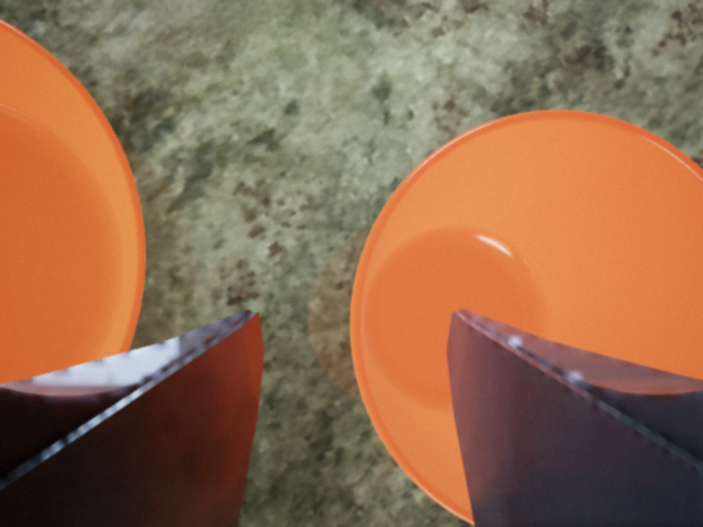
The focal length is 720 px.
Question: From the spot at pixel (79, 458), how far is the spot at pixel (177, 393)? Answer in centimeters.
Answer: Approx. 2.3 centimeters.

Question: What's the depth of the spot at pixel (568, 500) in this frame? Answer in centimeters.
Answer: Approx. 6.5 centimeters.

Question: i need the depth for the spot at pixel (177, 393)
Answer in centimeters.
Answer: Approx. 7.3 centimeters.

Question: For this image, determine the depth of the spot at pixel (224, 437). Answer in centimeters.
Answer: Approx. 9.6 centimeters.

